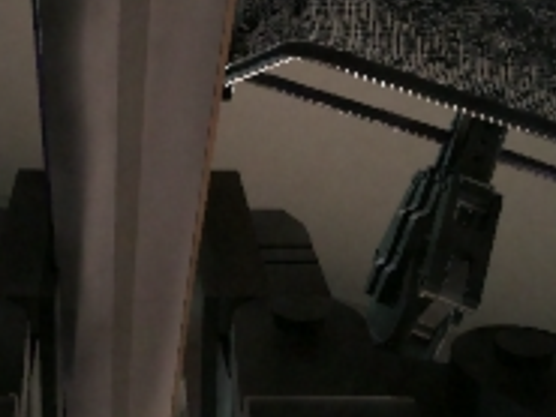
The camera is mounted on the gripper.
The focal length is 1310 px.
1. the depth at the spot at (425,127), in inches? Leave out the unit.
24.6
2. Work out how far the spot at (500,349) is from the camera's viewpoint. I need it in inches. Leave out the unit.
4.4
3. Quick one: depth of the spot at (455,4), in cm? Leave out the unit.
54.6
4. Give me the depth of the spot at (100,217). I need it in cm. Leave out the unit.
12.5
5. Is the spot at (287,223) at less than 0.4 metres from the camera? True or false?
true
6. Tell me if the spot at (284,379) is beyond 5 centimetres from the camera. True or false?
true
